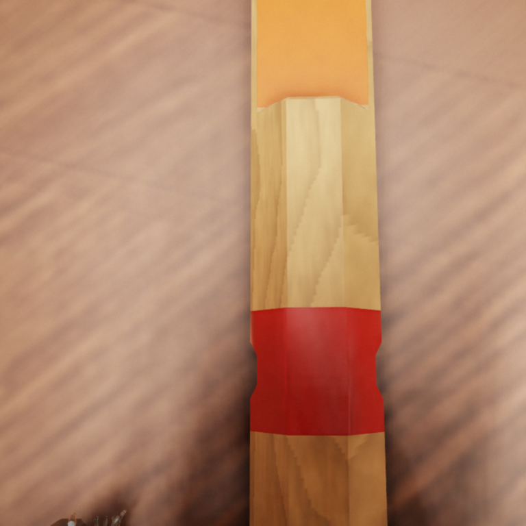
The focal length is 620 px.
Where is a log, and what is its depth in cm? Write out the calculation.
Location: (298, 59)
Edges: (250, 263), (379, 263)
Size in the image = 379 - 250 = 129 px
Physical size ~ 2.0 cm
Depth = focal length * physical size / size in the image = 620 * 2.0 / 129 = 9.6 cm
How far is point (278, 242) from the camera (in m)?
0.09
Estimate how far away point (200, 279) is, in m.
0.11
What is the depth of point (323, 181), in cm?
9.3
